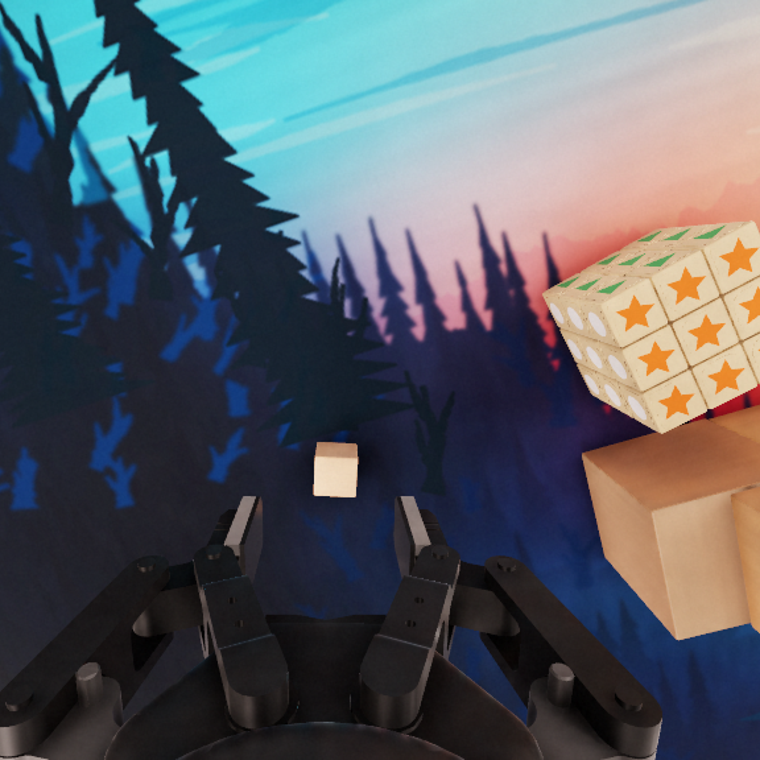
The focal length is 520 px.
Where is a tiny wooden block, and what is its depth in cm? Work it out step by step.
Location: (342, 482)
Edge pixels: (335, 443), (335, 495)
Apparent size = 495 − 443 = 52 px
True size ≈ 2.5 cm
Distance = focal length × true size ÷ apparent size = 520 × 2.5 ÷ 52 = 25.0 cm
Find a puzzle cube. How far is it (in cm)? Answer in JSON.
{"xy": [696, 322], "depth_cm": 18.0}
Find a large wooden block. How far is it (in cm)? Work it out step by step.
Location: (698, 590)
Edge pixels: (687, 423), (738, 625)
Apparent size = √((738 − 687)² + (625 − 423)²) = 208 px
True size ≈ 8.5 cm
Distance = focal length × true size ÷ apparent size = 520 × 8.5 ÷ 208 = 21.2 cm
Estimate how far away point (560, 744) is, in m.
0.104
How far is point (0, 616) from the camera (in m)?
0.281
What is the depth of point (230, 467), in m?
0.258
